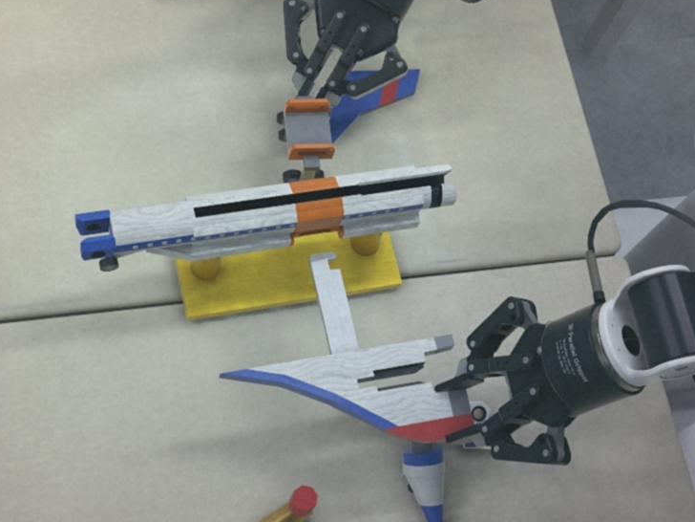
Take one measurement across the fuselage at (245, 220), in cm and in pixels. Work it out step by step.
Real size ~ 32.1 cm
Endpoints: (80, 245), (457, 189)
Apparent size = sqrt((457 - 80)**2 + (245 - 189)**2) = 381 px
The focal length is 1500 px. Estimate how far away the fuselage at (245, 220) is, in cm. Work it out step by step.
Distance = focal length * real size / apparent size = 1500 * 32.1 / 381 = 126.4 cm
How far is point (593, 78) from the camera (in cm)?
260.0
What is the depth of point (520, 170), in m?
1.46
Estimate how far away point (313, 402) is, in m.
1.33
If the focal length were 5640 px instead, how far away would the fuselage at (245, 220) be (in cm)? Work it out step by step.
Distance = focal length * real size / apparent size = 5640 * 32.1 / 381 = 475.2 cm
